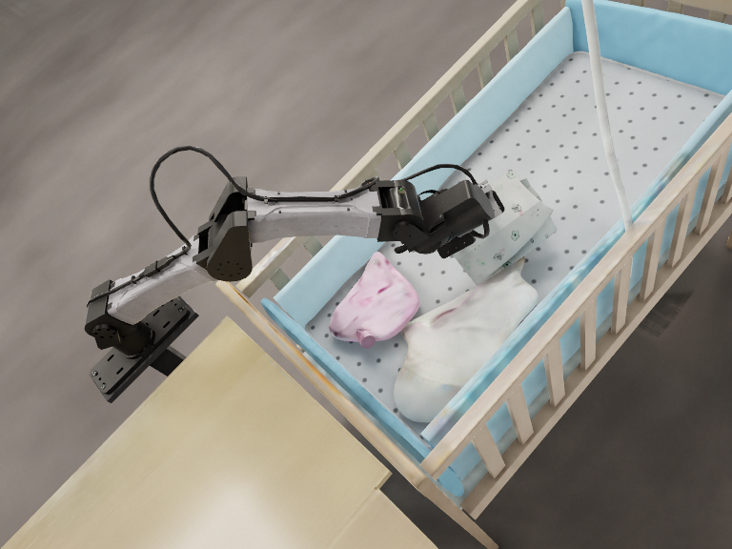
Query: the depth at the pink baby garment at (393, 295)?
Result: 43.4 inches.
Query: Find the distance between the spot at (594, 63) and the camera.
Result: 26.8 inches.
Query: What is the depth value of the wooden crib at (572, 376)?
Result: 42.3 inches.
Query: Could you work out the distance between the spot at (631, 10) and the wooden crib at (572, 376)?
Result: 29.8 inches.
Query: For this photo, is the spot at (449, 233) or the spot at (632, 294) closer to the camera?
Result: The spot at (449, 233).
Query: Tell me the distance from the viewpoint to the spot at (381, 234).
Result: 31.7 inches.
